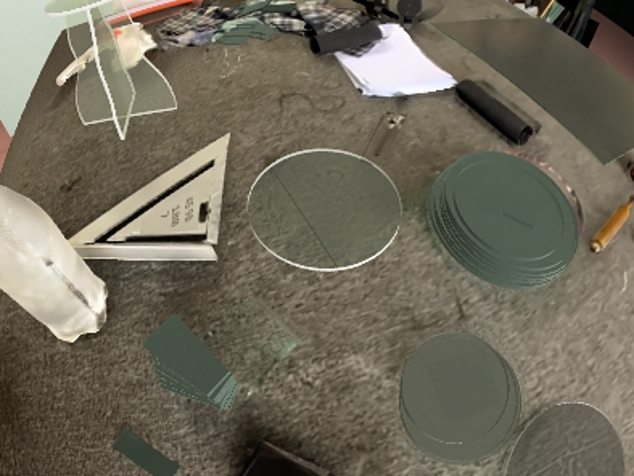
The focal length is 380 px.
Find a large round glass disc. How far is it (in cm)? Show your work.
Location: (335, 203)
Edges: (248, 210), (402, 210)
Size in the image = 402 - 248 = 154 px
Physical size ~ 16.9 cm
Distance from the camera = focal length * physical size / size in the image = 380 * 16.9 / 154 = 41.7 cm
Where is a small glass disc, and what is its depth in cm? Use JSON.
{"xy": [467, 398], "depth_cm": 26.5}
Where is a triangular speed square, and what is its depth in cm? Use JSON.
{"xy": [193, 203], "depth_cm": 41.2}
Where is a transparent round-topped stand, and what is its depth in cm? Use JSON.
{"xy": [108, 37], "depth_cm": 43.2}
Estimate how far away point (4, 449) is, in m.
0.24
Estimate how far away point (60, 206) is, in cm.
42.9
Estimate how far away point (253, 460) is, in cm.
23.6
